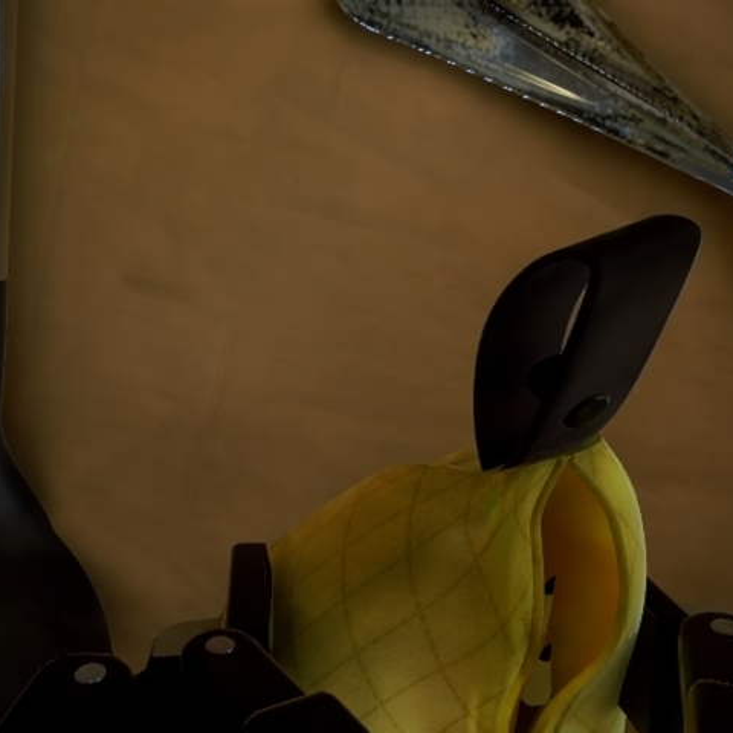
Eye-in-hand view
- fingertips—the silver fork at (564, 78) distance in centimeters? No need to be exact. Just the number.
= 13
